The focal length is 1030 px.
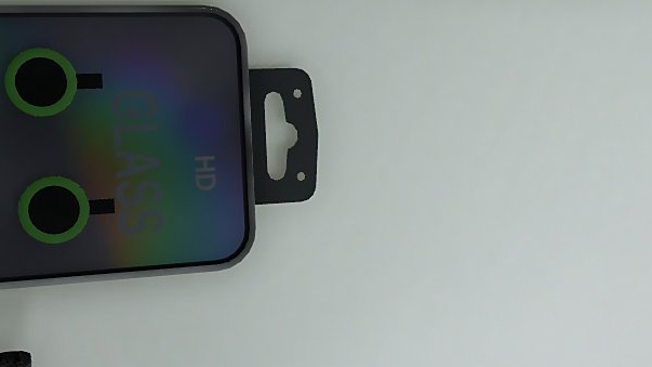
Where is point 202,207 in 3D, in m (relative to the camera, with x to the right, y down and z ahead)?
(-0.025, 0.005, 0.214)

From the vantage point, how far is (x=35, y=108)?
0.668 feet

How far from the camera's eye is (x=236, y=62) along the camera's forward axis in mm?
215

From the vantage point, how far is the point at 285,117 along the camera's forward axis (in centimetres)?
22.3

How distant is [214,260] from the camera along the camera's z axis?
21.6 centimetres

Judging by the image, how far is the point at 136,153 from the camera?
0.690 ft

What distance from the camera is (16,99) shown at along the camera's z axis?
0.664 ft

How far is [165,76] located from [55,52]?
0.022 m

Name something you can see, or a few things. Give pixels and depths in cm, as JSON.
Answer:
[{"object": "packet", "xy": [51, 191], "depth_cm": 20.5}]

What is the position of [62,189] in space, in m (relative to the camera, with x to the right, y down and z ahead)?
(-0.052, 0.001, 0.206)

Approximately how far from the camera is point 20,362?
18.5cm

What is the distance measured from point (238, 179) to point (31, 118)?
42 millimetres

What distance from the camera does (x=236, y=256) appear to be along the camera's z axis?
0.216 meters

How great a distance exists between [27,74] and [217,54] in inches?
1.47

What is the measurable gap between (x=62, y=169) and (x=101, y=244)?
1.7 centimetres
